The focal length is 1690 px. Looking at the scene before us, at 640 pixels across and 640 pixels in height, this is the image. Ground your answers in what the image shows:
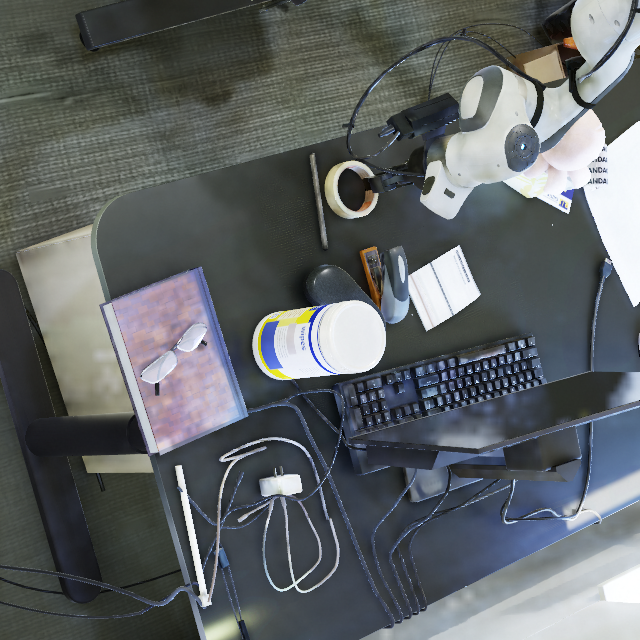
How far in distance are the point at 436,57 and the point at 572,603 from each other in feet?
4.638

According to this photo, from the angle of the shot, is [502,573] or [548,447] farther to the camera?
[502,573]

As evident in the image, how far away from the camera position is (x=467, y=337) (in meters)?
2.931

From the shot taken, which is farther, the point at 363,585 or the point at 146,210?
the point at 363,585

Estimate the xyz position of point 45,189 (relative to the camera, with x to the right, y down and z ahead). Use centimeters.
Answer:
(-53.5, -25.4, 328.4)

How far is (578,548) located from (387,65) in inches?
46.22

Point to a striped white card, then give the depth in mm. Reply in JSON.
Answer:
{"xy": [452, 271], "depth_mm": 2914}

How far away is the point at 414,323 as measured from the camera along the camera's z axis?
2.864 meters

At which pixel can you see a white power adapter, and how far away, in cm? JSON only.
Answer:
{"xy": [274, 483], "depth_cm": 261.7}

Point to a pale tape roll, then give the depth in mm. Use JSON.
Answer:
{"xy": [331, 182], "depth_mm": 2760}

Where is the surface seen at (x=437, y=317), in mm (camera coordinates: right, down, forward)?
(201, -4, 2888)

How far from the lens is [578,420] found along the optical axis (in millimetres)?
2521

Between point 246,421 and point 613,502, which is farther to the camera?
point 613,502

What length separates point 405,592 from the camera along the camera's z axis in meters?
2.807

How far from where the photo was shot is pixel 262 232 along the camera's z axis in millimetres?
2695

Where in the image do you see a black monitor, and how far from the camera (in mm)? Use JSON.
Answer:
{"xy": [534, 453], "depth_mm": 2668}

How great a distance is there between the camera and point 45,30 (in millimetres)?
3312

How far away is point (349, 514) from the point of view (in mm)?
2751

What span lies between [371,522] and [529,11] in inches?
69.14

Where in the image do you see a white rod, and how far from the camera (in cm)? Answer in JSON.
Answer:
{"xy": [202, 588], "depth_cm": 256.4}

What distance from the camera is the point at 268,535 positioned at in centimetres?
265.5

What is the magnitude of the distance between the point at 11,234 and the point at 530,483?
43.08 inches
